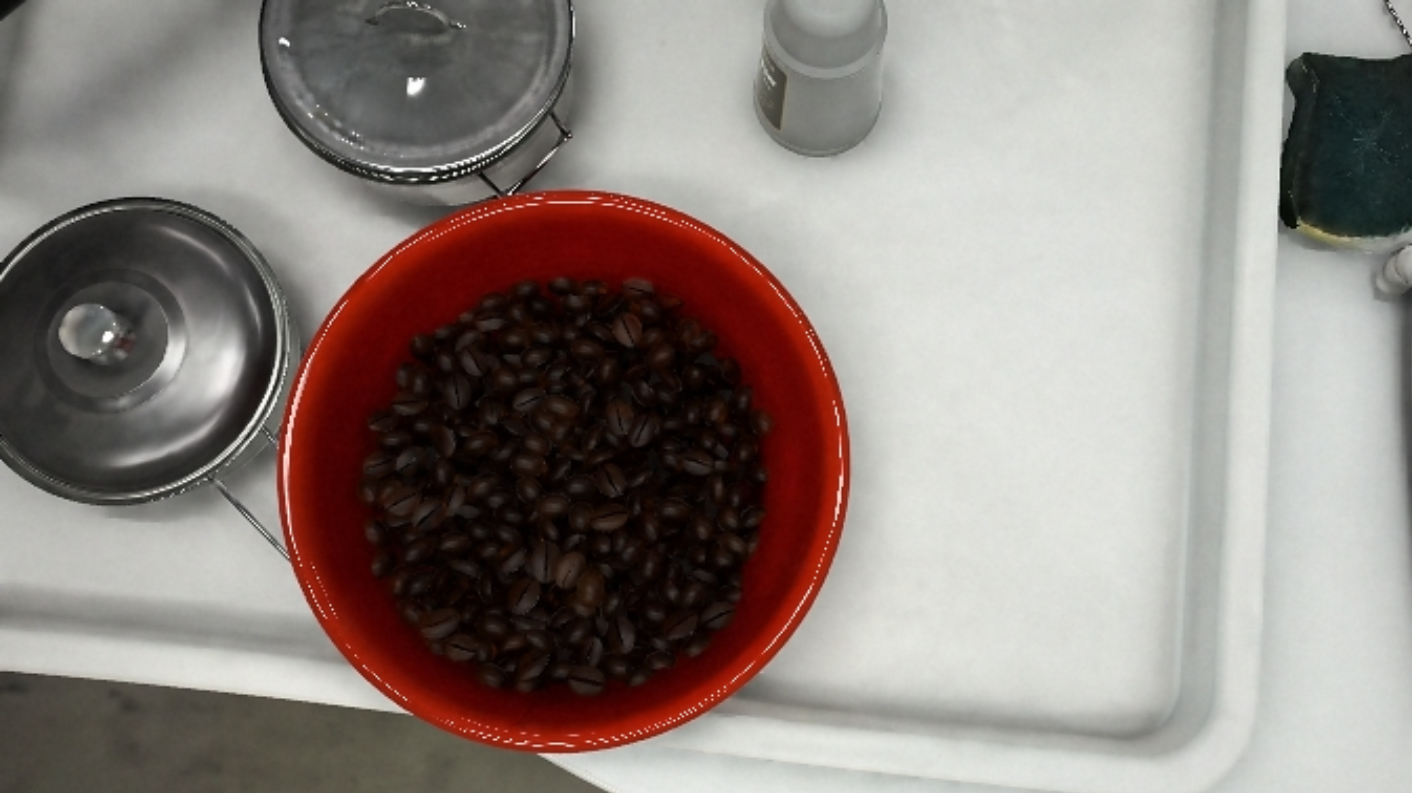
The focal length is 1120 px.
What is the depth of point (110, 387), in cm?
33.6
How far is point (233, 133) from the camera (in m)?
0.390
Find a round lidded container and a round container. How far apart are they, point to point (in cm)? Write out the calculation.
Round lidded container: pixel (97, 322), depth ≈ 32.8 cm
Round container: pixel (273, 420), depth ≈ 36.3 cm
Difference in the image plane ≈ 4.5 cm
Depth difference = 36.3 − 32.8 = 3.5 cm
Total distance = √(difference in the image plane² + depth difference²) = √(4.5² + 3.5²) = 5.7 cm
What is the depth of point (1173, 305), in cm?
39.4
